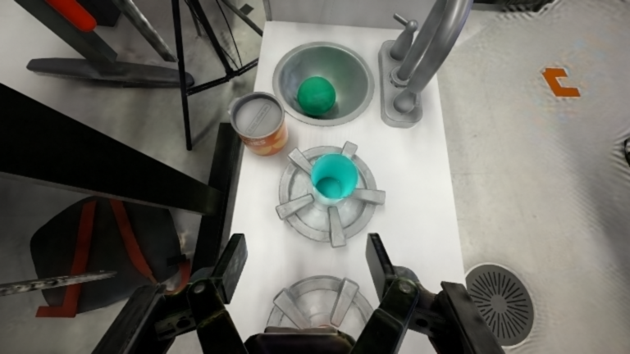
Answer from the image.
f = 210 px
Looking through the camera, the tin can at column 267, row 145 is about 26.4 cm away.
Between the spot at column 216, row 174 and the teal cup at column 341, row 179, the nearer to the camera turns out to be the teal cup at column 341, row 179.
The teal cup at column 341, row 179 and the tin can at column 267, row 145 sit about 10.4 cm from each other.
